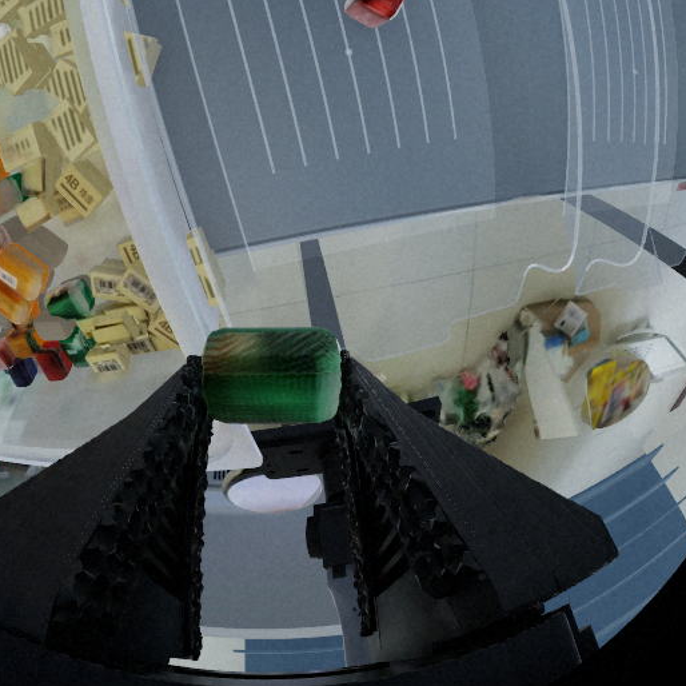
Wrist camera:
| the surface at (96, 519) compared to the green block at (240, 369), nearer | The surface at (96, 519). |
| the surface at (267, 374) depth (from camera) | 0.084m. |
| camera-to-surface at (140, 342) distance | 0.232m. |
